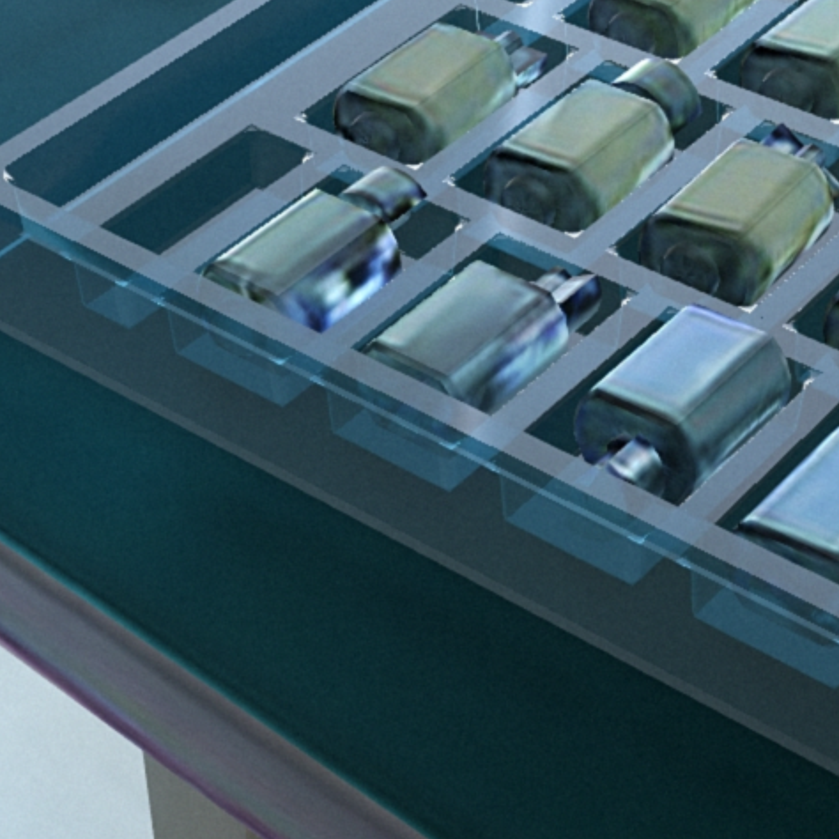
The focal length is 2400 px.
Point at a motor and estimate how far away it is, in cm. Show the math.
Location: (691, 236)
Edges: (699, 173), (789, 266)
Apparent span = sqrt((789 - 699)^2 + (266 - 173)^2) = 129 px
Real span ≈ 2.0 cm
Distance = focal length * real span / apparent span = 2400 * 2.0 / 129 = 37.2 cm
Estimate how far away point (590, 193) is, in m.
0.37
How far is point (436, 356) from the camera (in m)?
0.33
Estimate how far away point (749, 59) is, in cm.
39.5
